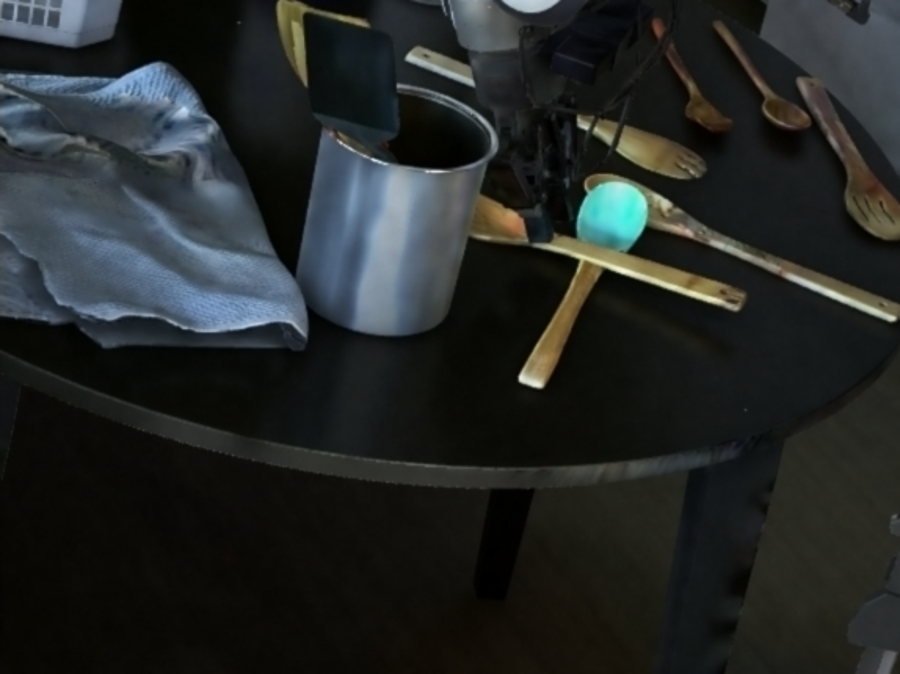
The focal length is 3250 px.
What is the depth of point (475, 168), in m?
2.548
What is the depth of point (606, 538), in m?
3.762
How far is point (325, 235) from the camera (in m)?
2.570
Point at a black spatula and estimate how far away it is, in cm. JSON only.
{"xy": [336, 49], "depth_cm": 244.5}
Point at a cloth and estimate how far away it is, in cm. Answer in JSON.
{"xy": [110, 226], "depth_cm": 261.8}
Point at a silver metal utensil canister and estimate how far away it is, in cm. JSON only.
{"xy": [405, 215], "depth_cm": 253.6}
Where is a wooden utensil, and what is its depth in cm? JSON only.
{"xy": [496, 218], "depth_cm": 278.2}
